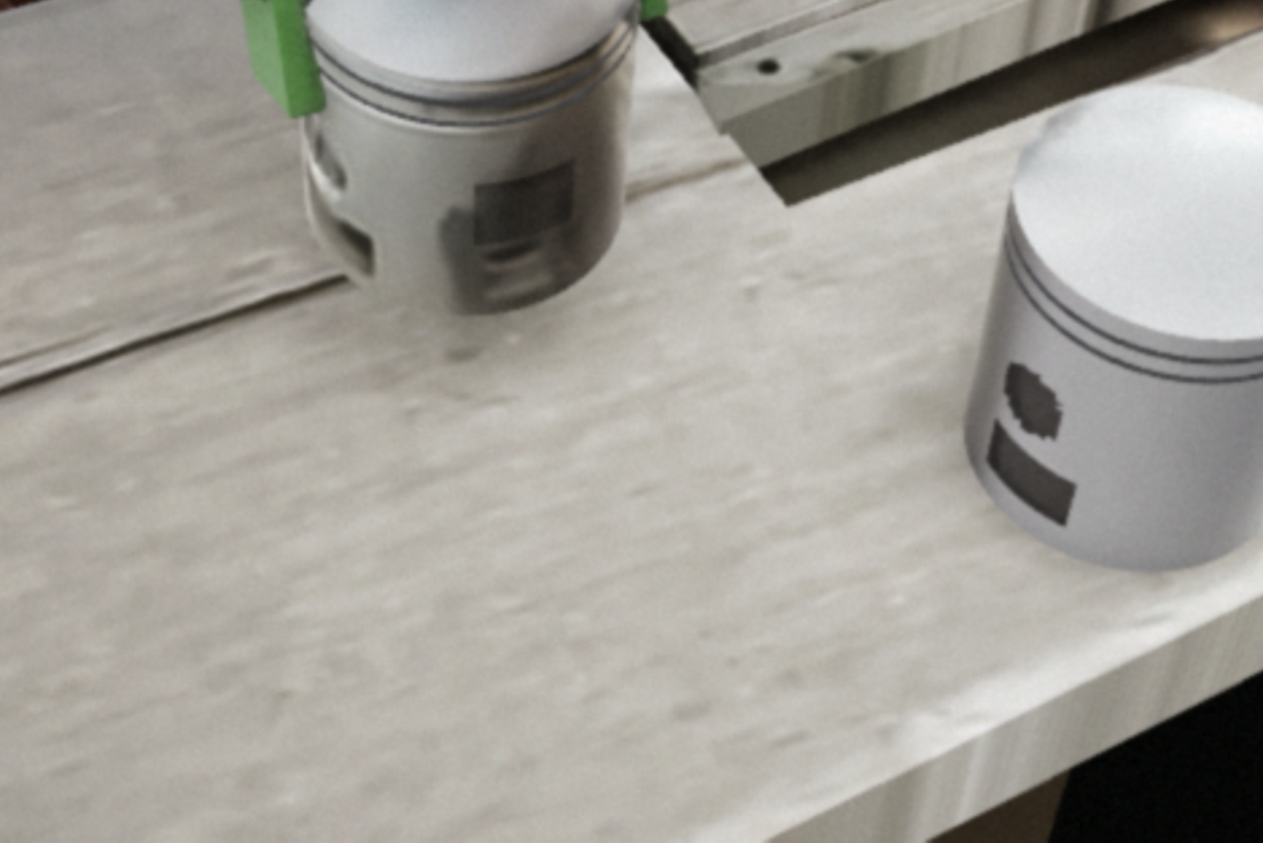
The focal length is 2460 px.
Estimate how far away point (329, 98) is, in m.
0.466
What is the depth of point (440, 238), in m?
0.479
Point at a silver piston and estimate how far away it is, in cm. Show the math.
Position in the image: (432, 176)
Edges: (320, 78), (635, 74)
Size in pixels = sqrt((635 - 320)^2 + (78 - 74)^2) = 315 px
Physical size ≈ 6.1 cm
Depth = focal length * physical size / size in pixels = 2460 * 6.1 / 315 = 47.6 cm
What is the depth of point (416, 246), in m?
0.482
